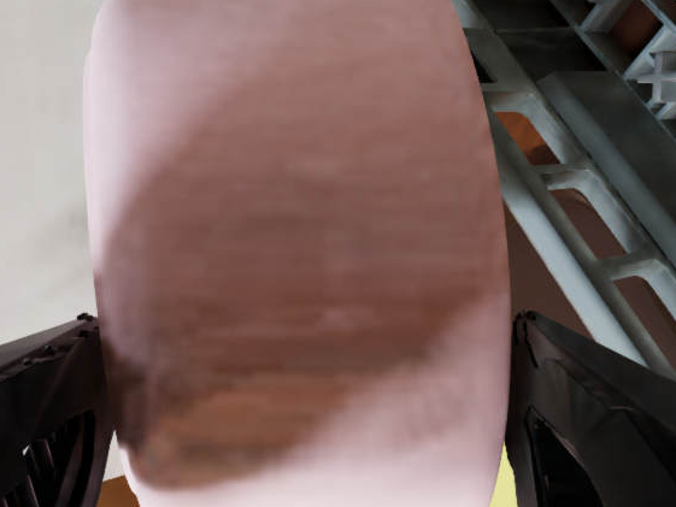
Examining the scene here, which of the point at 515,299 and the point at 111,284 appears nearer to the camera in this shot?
the point at 111,284

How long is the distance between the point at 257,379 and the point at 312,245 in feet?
0.06

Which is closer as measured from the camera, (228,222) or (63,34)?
(228,222)

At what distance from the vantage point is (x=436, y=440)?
84 mm

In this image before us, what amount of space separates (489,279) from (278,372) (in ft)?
0.09

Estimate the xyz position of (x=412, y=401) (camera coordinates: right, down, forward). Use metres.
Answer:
(0.009, 0.018, 0.082)

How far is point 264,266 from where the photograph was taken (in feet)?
0.26

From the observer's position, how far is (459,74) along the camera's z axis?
3.20 inches

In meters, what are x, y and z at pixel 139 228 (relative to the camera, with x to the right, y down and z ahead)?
(-0.023, -0.003, 0.079)

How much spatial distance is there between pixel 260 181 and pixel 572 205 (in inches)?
10.44

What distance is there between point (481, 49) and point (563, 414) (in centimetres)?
21.2

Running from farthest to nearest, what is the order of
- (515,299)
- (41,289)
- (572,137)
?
(41,289) → (515,299) → (572,137)

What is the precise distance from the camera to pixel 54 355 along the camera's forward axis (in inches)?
3.03

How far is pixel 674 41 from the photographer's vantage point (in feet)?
0.85

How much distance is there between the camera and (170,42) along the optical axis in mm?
87

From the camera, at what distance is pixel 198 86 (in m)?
0.08

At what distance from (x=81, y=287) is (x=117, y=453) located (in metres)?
0.44

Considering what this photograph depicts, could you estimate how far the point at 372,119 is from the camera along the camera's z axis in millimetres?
80

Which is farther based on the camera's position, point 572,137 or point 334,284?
point 572,137

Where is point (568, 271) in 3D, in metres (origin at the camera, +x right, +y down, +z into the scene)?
(0.069, 0.005, 0.202)

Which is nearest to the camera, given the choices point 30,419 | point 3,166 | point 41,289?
point 30,419

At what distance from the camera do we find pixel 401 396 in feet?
0.27

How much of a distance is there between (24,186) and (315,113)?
0.52 meters
